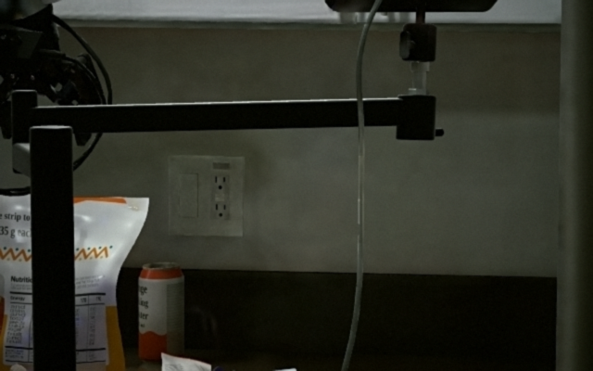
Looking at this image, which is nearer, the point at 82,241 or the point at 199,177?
the point at 82,241

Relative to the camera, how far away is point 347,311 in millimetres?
3104

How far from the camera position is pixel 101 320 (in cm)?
255.3

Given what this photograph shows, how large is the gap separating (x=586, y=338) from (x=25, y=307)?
1603mm

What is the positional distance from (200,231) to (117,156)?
0.487 feet

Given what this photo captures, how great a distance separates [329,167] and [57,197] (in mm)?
1310

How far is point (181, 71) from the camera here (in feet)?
10.24

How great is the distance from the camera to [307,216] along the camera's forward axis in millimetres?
3117

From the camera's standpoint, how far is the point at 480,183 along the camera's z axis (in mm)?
3080

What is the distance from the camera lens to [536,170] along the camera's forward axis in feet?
10.06

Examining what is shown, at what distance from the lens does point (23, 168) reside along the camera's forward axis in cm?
191.7

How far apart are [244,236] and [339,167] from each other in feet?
0.51

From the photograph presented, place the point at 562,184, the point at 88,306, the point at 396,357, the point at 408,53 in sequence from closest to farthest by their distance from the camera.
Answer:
the point at 562,184 → the point at 408,53 → the point at 88,306 → the point at 396,357

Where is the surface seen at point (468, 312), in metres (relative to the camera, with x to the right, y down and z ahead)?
(0.222, 0.163, 3.083)

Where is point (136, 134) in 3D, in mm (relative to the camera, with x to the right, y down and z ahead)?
(-210, -66, 3139)

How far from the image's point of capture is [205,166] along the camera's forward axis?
3.12 m

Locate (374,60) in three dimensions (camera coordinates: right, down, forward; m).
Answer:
(0.101, -0.161, 3.084)

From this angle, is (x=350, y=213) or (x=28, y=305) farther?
(x=350, y=213)

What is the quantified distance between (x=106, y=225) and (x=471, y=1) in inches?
27.00

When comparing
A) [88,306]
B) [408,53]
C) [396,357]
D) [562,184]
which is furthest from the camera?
[396,357]

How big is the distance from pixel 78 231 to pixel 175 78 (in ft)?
1.90

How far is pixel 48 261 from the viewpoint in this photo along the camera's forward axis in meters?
1.82

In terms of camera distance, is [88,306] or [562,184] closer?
[562,184]
